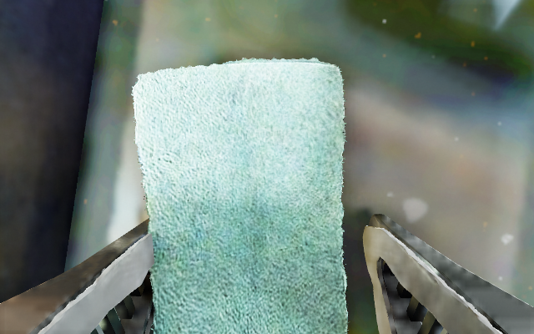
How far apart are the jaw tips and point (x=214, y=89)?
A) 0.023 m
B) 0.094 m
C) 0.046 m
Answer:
C)
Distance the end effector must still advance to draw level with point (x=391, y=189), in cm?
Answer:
1.0 cm
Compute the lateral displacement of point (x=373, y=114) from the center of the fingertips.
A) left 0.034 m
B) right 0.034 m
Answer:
B)
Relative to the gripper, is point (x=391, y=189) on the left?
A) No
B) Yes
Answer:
A)
